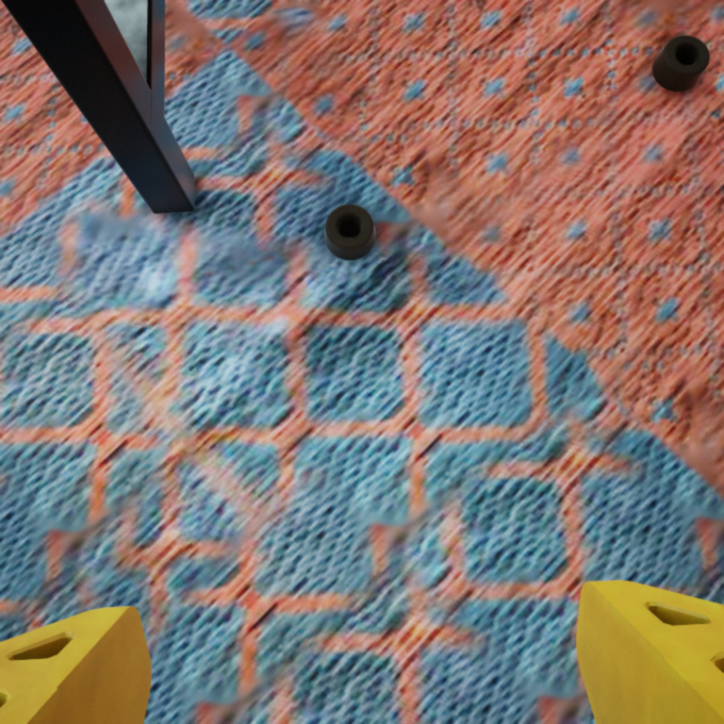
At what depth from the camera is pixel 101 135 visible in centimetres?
27.2

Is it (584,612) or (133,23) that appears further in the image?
(133,23)

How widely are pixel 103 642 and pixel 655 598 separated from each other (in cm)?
6.4

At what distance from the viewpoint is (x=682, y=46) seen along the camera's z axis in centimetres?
34.7

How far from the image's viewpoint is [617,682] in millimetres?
80

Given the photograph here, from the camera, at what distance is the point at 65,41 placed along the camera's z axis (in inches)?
8.64

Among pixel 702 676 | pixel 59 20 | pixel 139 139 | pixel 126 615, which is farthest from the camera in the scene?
pixel 139 139

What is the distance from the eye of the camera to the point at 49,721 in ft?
0.22

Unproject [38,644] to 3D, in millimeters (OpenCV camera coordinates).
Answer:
(-37, 32, 78)

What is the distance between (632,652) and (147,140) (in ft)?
0.87

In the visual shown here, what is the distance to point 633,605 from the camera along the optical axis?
0.08 m

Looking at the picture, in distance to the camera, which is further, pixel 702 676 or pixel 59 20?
pixel 59 20

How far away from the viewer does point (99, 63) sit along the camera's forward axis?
0.758 feet

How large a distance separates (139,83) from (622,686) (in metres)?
0.26

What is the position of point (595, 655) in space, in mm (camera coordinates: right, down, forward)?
(29, 37, 86)

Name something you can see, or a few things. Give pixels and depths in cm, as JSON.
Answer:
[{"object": "small black hollow cylinder", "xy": [676, 55], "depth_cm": 35.2}]

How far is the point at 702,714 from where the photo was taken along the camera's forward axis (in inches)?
2.37
